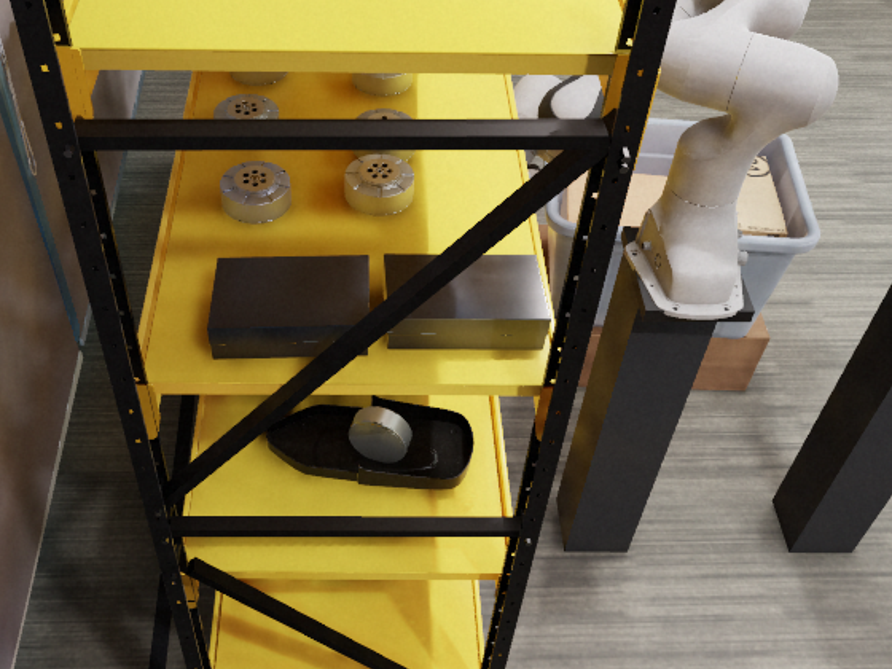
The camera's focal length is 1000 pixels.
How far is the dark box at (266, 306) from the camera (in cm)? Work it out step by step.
Real size ~ 18.0 cm
Opposite edges: (210, 308), (369, 305)
Size in pixels = sqrt((369 - 210)**2 + (308 - 305)**2) = 159 px
Depth = focal length * real size / size in pixels = 1000 * 18.0 / 159 = 113.2 cm
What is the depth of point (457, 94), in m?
1.518
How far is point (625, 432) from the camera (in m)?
1.888
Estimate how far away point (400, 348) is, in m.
1.157
